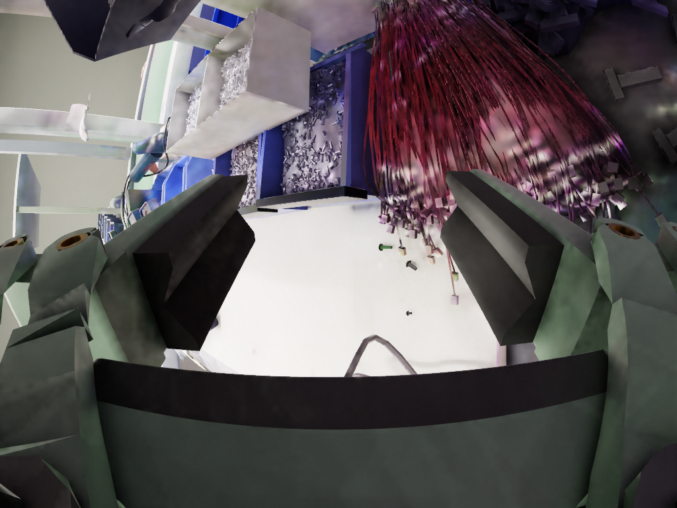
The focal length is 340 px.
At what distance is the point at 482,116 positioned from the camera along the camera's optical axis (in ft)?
0.57

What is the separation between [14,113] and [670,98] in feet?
3.33

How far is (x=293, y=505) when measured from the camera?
0.62 inches

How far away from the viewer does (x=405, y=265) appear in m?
0.29

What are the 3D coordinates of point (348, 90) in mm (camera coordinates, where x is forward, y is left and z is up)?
(241, -8, 127)

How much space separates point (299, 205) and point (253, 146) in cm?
13.1

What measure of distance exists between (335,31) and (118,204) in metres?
1.18

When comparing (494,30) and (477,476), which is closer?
(477,476)

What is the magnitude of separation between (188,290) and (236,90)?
11.25 inches

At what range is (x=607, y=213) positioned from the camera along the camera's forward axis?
0.17 meters

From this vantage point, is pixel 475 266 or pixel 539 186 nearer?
pixel 475 266

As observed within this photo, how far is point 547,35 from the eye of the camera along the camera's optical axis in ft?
0.56

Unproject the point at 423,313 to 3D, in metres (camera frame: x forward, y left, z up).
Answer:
(0.279, -0.073, -0.051)

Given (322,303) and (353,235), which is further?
(322,303)

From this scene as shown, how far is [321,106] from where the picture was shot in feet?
0.94

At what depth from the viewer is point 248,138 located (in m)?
0.34

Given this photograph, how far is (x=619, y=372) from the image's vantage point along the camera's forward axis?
0.02 m
